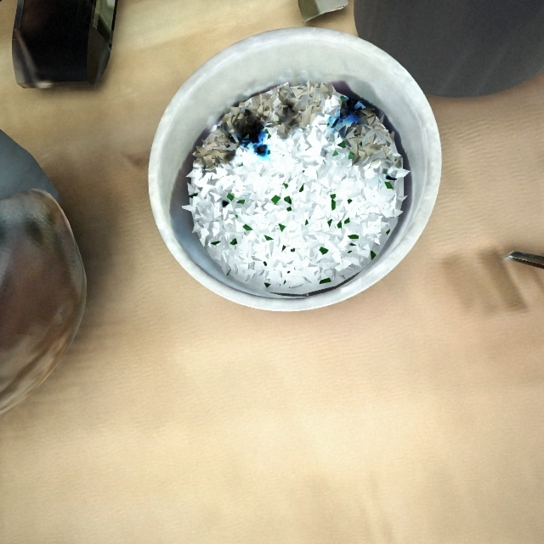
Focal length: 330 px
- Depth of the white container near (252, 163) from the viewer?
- Around 0.111m
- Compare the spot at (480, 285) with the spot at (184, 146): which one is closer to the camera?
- The spot at (184, 146)
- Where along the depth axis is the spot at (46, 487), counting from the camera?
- Around 0.151m
